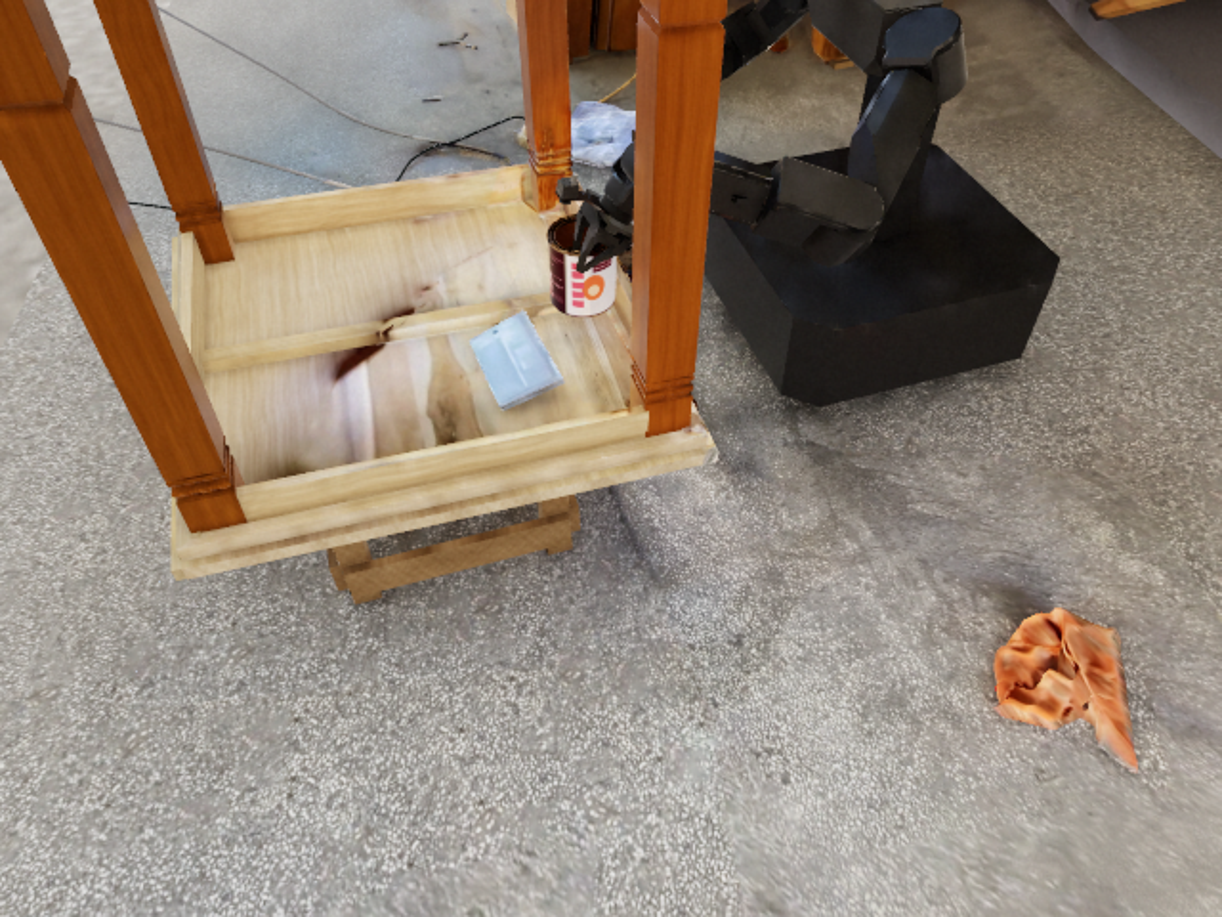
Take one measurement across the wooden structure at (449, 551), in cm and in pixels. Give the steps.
Physical span ≈ 44.7 cm
Edge pixels: (332, 578), (580, 523)
Span in pixels = √((580 - 332)² + (578 - 523)²) = 254 px
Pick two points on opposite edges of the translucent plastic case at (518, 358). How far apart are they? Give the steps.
Physical span ≈ 10.5 cm
Edge pixels: (485, 376), (543, 346)
Span in pixels = √((543 - 485)² + (376 - 346)²) = 65 px
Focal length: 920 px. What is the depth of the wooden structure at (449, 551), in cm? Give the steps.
Depth = focal length × physical span / span in pixels = 920 × 44.7 / 254 = 161.9 cm
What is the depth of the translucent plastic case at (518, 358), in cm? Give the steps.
Depth = focal length × physical span / span in pixels = 920 × 10.5 / 65 = 148.6 cm
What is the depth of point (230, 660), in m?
1.590
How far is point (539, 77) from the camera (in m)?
1.604
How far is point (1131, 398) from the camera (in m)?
1.983
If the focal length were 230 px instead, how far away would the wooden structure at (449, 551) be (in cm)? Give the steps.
Depth = focal length × physical span / span in pixels = 230 × 44.7 / 254 = 40.5 cm
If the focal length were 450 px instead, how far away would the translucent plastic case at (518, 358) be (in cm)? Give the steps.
Depth = focal length × physical span / span in pixels = 450 × 10.5 / 65 = 72.7 cm
